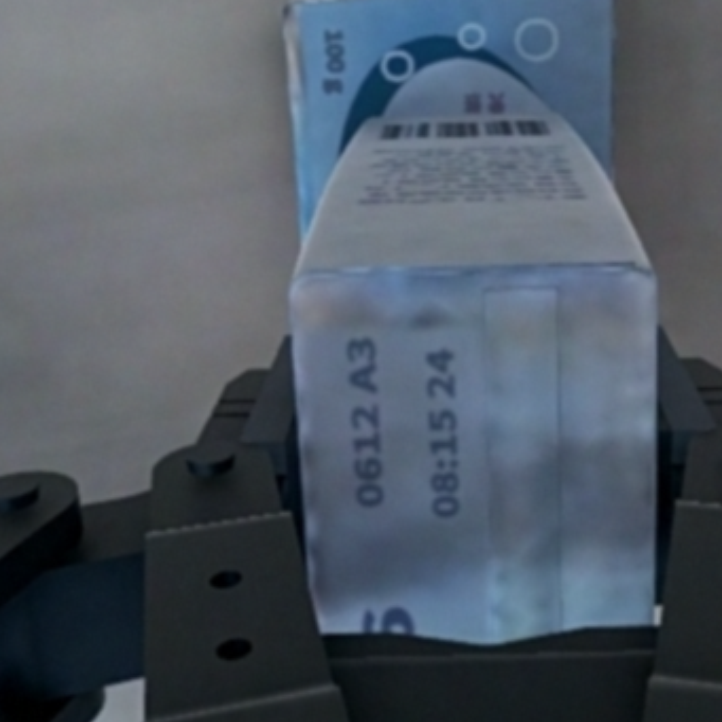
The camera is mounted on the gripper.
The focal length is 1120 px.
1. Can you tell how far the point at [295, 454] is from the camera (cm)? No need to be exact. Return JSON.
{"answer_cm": 13}
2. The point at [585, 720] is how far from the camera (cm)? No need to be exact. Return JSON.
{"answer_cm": 8}
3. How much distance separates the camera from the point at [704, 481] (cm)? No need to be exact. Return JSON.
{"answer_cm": 11}
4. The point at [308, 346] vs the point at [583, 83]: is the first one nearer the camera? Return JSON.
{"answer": true}
